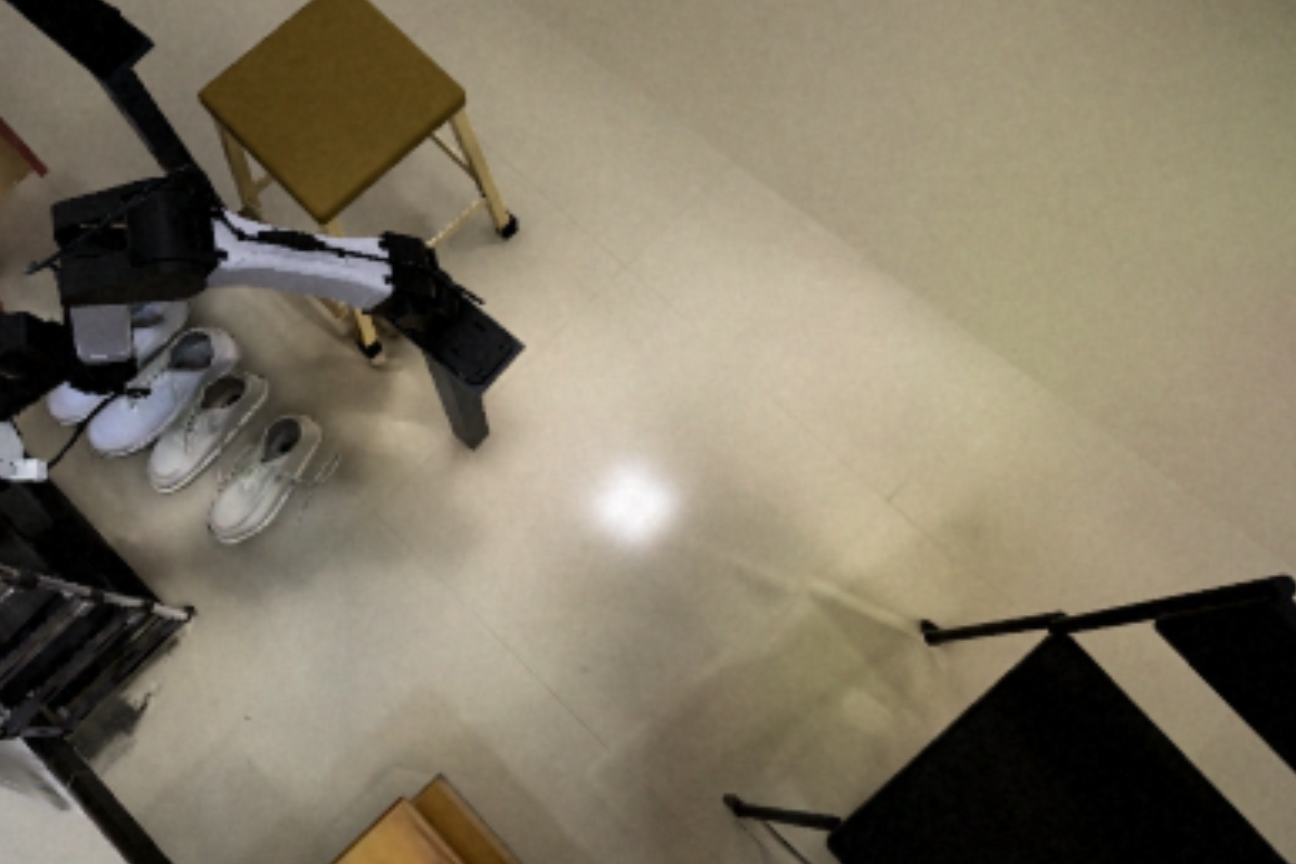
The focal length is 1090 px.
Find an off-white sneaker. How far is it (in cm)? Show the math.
Pixel: (222, 423)
Edges: (154, 486), (254, 375)
Apparent span = sqrt((254 - 154)^2 + (486 - 375)^2) = 149 px
Real span ≈ 24.0 cm
Distance = focal length * real span / apparent span = 1090 * 24.0 / 149 = 175.6 cm
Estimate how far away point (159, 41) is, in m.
2.034
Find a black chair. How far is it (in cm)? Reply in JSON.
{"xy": [959, 835], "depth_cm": 118.4}
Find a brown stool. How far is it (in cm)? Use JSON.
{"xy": [306, 82], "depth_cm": 148.4}
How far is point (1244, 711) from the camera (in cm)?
98.6
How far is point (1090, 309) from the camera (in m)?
1.810
